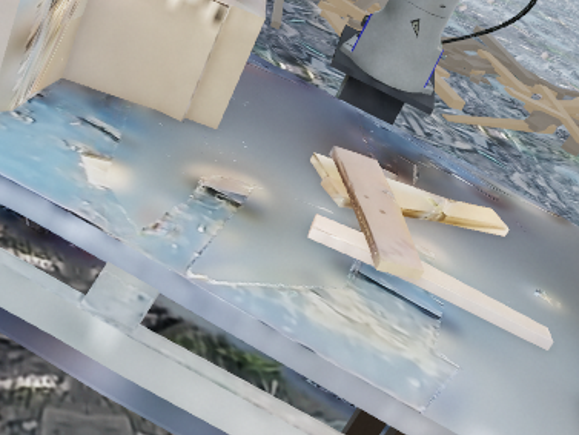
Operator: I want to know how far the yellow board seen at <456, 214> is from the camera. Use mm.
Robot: 1224 mm
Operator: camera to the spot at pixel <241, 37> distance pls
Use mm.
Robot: 1083 mm
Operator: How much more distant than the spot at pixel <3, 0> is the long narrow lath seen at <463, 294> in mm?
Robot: 161 mm
